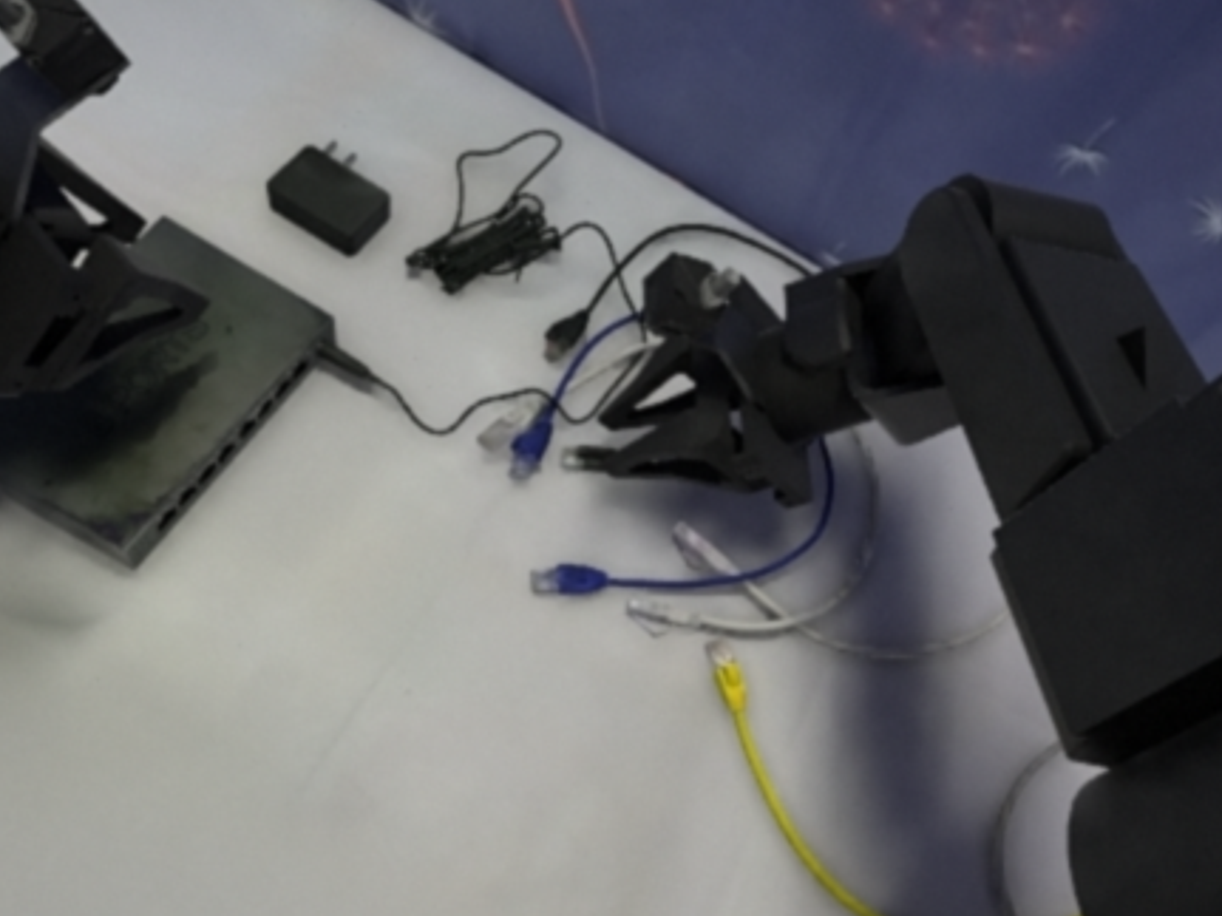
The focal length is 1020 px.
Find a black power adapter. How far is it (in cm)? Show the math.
Pixel: (327, 205)
Opposite edges: (300, 229), (356, 173)
Span in the image = sqrt((356 - 300)**2 + (229 - 173)**2) = 79 px
True span ~ 4.4 cm
Depth = focal length * true span / span in the image = 1020 * 4.4 / 79 = 56.8 cm
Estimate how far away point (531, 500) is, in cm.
55.0
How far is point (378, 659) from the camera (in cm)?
49.5
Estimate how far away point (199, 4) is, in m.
0.60
